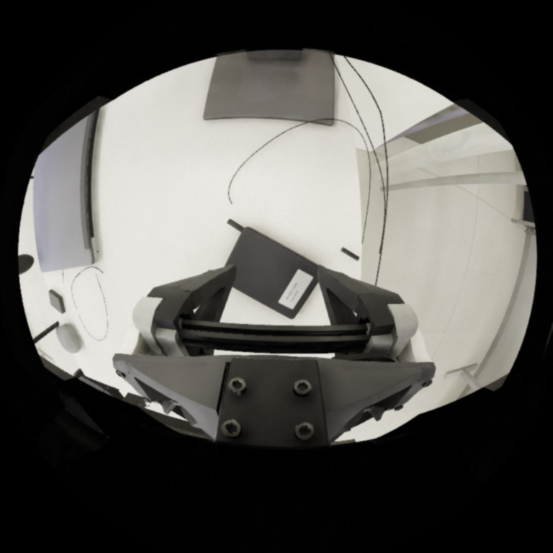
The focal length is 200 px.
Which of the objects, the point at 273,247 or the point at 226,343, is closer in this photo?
the point at 226,343

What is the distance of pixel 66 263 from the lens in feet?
0.67

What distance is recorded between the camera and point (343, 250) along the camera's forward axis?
0.21 metres

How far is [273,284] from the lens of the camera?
216mm

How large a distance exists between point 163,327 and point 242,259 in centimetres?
13.3

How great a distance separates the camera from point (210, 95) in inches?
6.07

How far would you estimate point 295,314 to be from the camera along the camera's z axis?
0.23m

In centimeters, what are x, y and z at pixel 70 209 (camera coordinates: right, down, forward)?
(-30.9, -10.1, 17.9)

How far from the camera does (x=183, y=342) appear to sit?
8.7 cm

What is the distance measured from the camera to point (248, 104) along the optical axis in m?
0.16

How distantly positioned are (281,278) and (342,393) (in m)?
0.17

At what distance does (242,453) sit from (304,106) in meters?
0.26

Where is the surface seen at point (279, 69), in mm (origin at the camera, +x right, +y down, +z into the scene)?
(3, -233, 142)

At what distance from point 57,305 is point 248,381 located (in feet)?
1.61

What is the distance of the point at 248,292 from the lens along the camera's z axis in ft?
0.72

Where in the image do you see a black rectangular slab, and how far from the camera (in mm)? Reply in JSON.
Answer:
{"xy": [273, 263], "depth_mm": 209}

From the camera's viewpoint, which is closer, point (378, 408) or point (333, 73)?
point (378, 408)

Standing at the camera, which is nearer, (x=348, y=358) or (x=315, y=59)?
(x=348, y=358)
